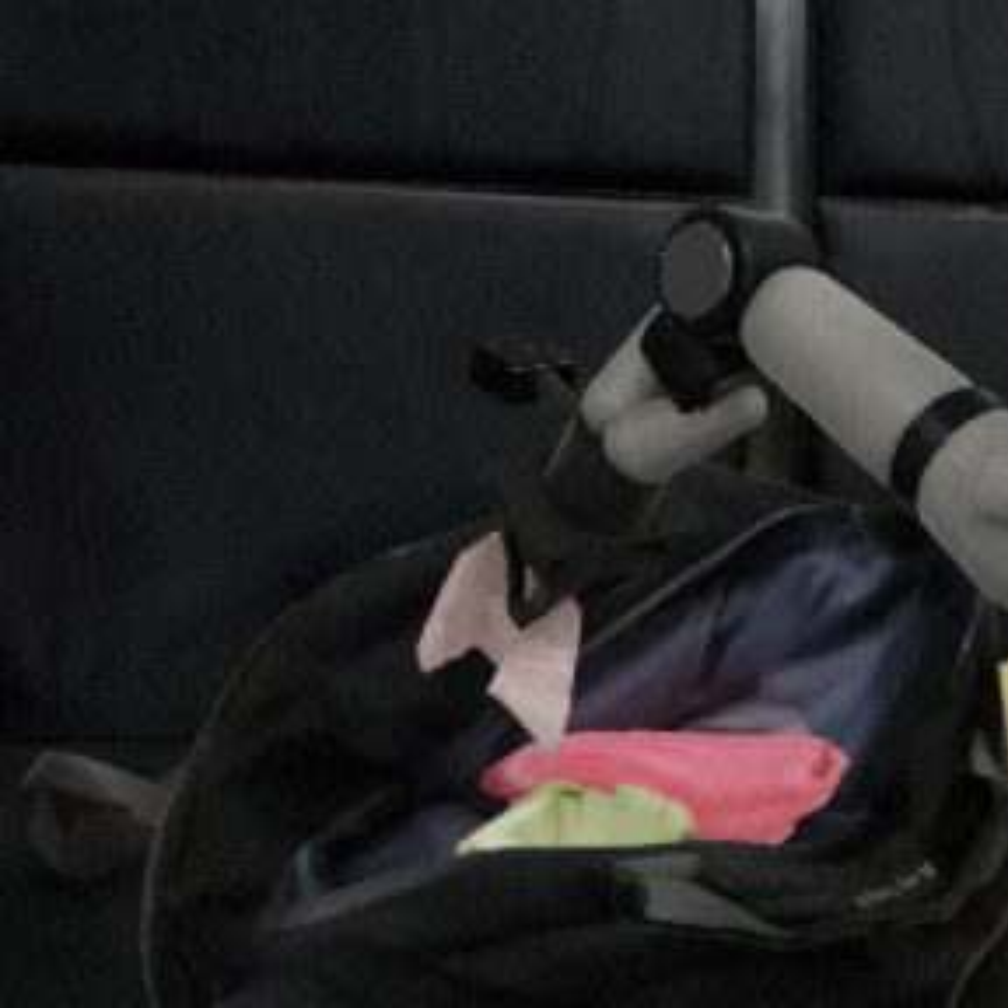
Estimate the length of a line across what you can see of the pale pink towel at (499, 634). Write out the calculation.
Actual size ≈ 8.8 cm
Edges: (443, 588), (570, 693)
Size in pixels = sqrt((570 - 443)^2 + (693 - 588)^2) = 165 px
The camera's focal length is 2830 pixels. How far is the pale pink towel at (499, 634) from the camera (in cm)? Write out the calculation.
Depth = focal length * actual size / size in pixels = 2830 * 8.8 / 165 = 150.9 cm
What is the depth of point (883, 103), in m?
1.84
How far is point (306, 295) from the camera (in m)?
1.75
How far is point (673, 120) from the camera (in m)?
1.80
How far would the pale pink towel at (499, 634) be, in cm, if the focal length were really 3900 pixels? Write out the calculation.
Depth = focal length * actual size / size in pixels = 3900 * 8.8 / 165 = 208.0 cm
